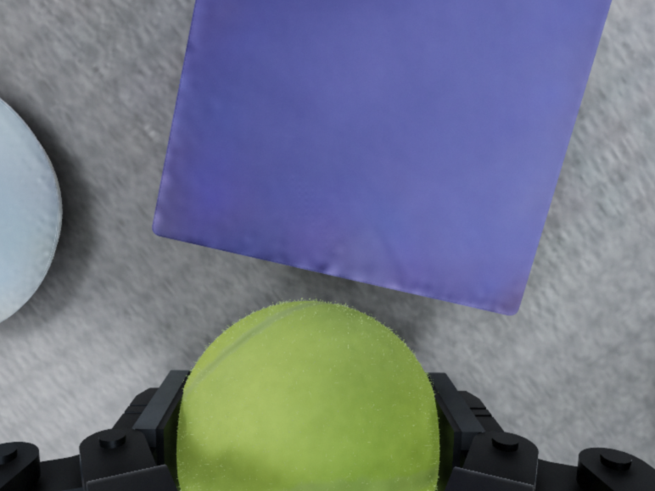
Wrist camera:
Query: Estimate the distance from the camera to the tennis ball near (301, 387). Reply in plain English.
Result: Looking through the camera, the tennis ball near (301, 387) is about 0.113 metres away.
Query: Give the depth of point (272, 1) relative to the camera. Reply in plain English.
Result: The z-distance from the camera to point (272, 1) is 0.093 metres.
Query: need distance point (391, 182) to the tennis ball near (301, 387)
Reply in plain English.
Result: The 3D distance between point (391, 182) and the tennis ball near (301, 387) comes to 0.045 metres.
